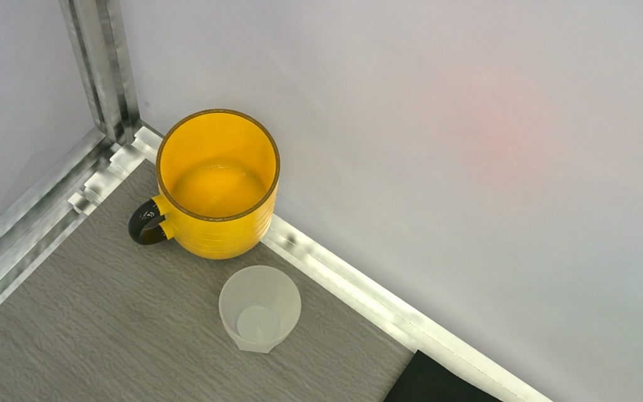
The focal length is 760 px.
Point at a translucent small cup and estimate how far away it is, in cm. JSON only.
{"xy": [248, 316], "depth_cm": 56.4}
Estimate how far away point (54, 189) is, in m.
0.647
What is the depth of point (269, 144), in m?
0.548
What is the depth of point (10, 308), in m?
0.556
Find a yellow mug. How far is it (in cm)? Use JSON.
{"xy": [237, 204], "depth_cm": 60.6}
